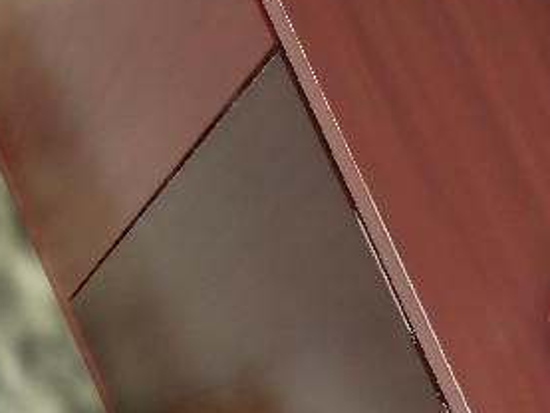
Of the two, point <90, 400> and point <52, 197>, which one is farther back?
Answer:
point <90, 400>
what depth is point <203, 175> at
In centimetres, please. Digits only.
Answer:
80.4
Distance from point <203, 175> to point <269, 22> (centimetres)? Digits only.
Answer:
19.8
How far off is point <370, 384> from whoever took this picture (centimetres)? Digits only.
Answer:
68.0
Who's closer to the camera, point <521, 239> or point <38, 215>?
Answer:
point <521, 239>
Give me the depth of point <269, 22>. In centimetres, please. Digits only.
Answer:
62.3
how far is it point <521, 239> to point <90, 400>
In centimetres, please. Digits only.
Answer:
94.8
